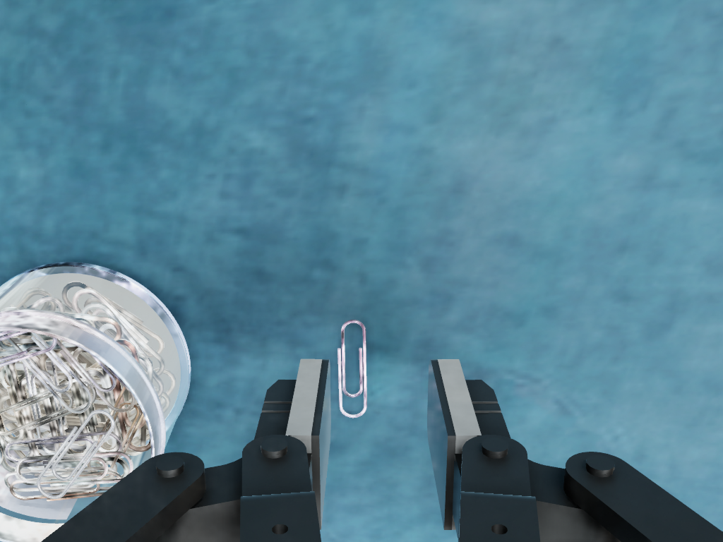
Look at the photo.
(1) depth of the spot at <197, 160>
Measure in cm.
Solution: 20.9 cm.
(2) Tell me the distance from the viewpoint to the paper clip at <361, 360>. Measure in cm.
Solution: 22.6 cm.
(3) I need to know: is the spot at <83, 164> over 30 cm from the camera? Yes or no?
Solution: No.
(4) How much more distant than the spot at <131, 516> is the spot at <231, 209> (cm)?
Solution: 7.1 cm.
